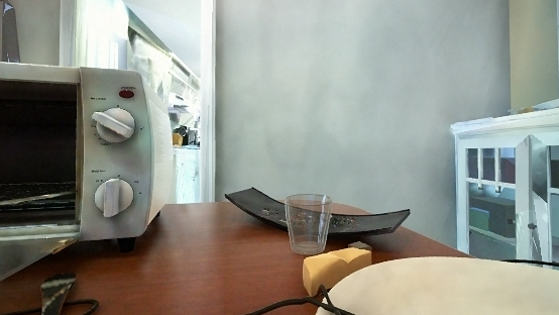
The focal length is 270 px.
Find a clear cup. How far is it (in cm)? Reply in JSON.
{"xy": [307, 234], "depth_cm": 29.2}
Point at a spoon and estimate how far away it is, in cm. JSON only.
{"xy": [64, 281], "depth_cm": 22.5}
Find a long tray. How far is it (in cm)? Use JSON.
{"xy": [351, 223], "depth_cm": 37.3}
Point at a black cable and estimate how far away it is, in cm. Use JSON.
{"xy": [331, 308], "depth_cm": 13.7}
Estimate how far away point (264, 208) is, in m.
0.450
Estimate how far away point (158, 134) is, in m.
0.364
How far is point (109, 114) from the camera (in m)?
0.282
